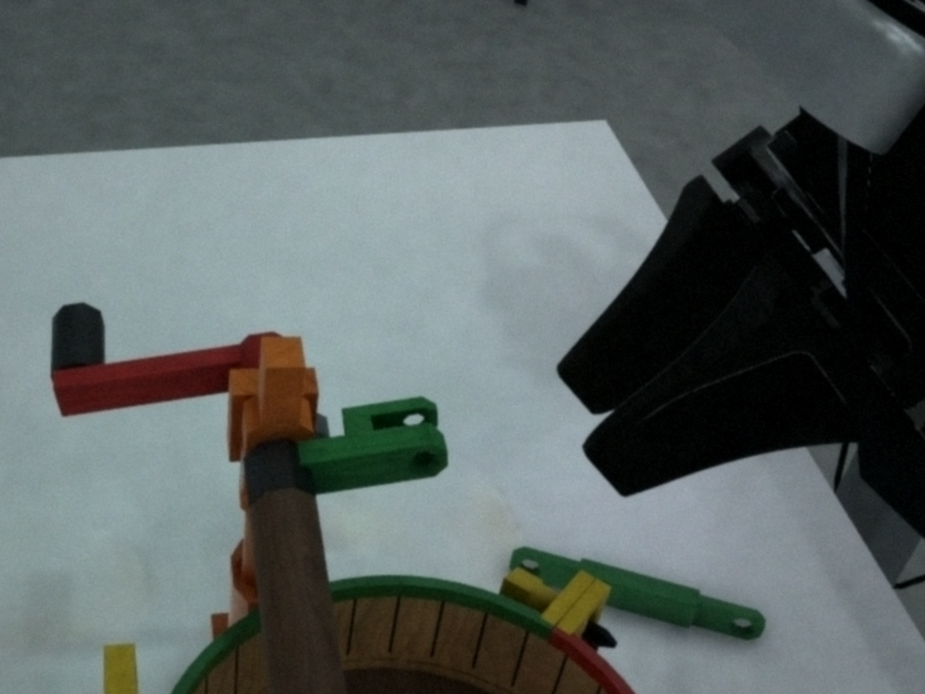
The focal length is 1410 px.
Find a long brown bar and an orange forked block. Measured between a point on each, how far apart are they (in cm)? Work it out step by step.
Long brown bar: pixel (305, 647), depth ≈ 44.1 cm
Orange forked block: pixel (291, 409), depth ≈ 49.6 cm
Gap in the image plane ≈ 7.5 cm
Depth gap = 49.6 - 44.1 = 5.5 cm
Distance = sqrt(gap in the image plane^2 + depth gap^2) = sqrt(7.5^2 + 5.5^2) = 9.3 cm
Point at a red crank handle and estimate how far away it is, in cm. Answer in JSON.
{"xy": [122, 381], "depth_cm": 54.1}
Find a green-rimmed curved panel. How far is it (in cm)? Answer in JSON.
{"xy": [491, 621], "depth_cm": 56.3}
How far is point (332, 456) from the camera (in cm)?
50.0
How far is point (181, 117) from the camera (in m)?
2.312
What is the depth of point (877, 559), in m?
0.833
